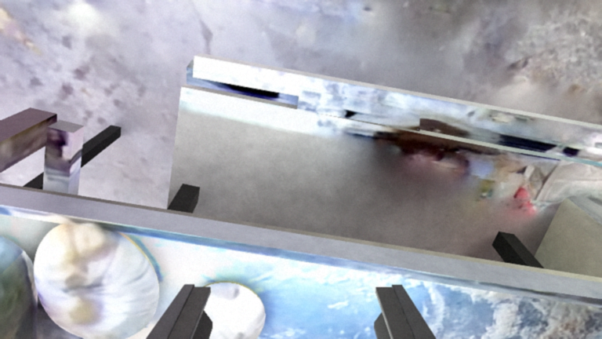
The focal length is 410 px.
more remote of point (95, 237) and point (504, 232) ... point (504, 232)
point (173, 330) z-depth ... 6 inches
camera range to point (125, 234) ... 15 inches
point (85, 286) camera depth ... 14 inches
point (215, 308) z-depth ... 15 inches
